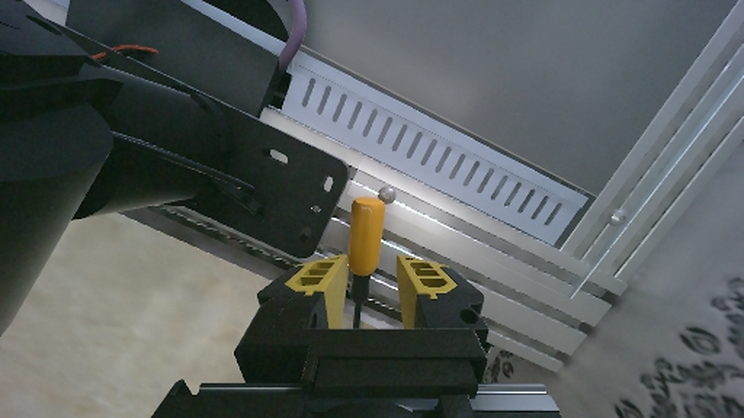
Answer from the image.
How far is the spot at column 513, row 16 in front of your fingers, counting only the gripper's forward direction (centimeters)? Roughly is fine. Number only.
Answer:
5
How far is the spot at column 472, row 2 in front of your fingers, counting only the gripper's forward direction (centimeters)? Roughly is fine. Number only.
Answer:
5
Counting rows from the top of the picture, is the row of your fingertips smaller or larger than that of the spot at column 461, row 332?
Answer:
smaller
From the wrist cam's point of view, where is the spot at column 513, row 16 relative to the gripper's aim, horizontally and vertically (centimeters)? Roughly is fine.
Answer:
right 8, up 14
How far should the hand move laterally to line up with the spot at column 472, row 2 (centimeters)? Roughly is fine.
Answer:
right 6
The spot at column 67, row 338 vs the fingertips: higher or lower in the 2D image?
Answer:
lower
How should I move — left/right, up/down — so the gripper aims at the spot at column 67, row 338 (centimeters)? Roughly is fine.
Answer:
left 25, down 8
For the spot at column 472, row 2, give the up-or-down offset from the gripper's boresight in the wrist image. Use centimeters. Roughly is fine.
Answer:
up 15
